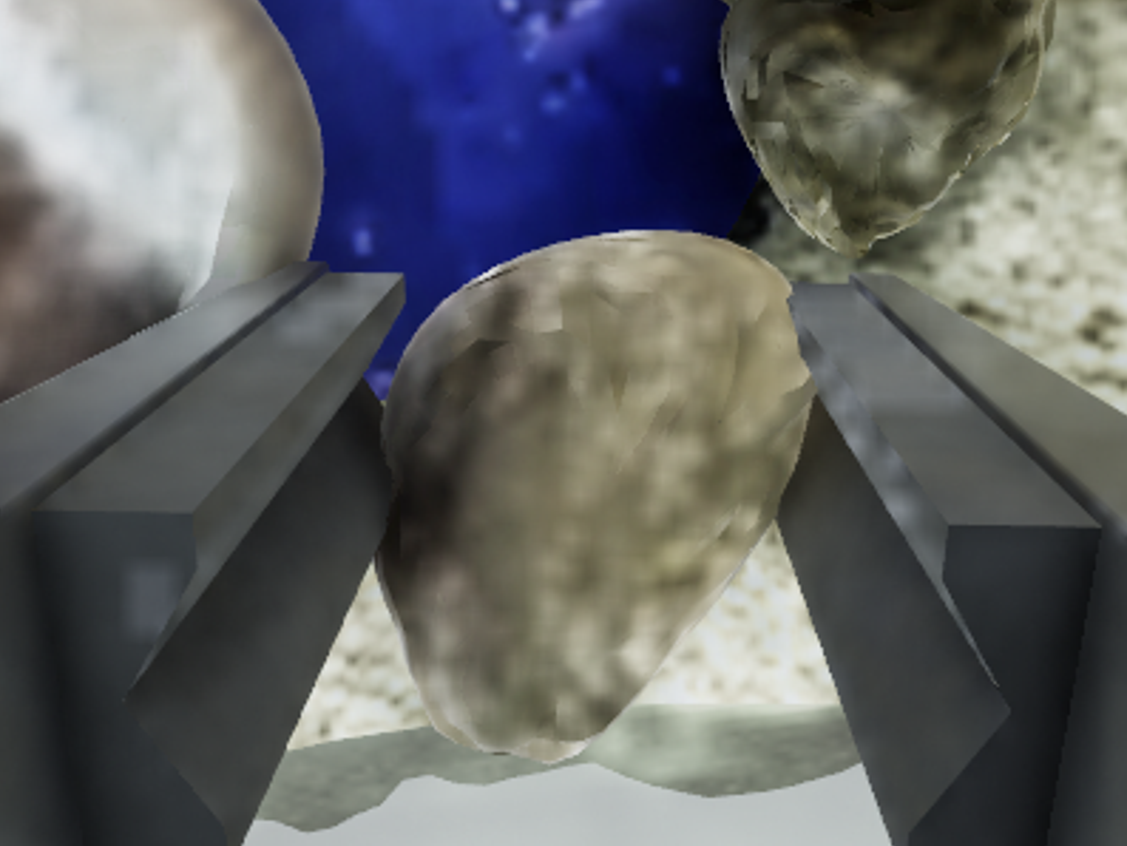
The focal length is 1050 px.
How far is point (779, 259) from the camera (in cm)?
13.0
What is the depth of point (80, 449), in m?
0.055
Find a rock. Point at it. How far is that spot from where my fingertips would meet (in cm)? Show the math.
Where the fingertips would meet: pixel (588, 379), depth ≈ 10.6 cm
Rock: pixel (600, 461), depth ≈ 9.3 cm
Ahead = object depth - fingertip depth = 9.3 - 10.6 = -1.3 cm
Right of the fingertips ≈ 0.2 cm
Down from the fingertips ≈ 0.7 cm
Total distance = √(ahead² + right² + down²) = √((-1.3)² + 0.2² + 0.7²) = 1.5 cm
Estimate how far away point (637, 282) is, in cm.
9.2
